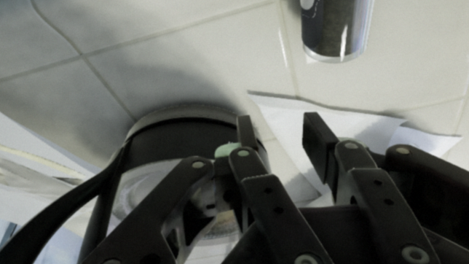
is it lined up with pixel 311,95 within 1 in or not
no
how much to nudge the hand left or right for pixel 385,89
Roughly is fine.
5 in right
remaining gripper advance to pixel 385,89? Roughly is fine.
about 4 in
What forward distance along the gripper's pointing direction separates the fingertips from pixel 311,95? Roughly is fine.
about 4 in
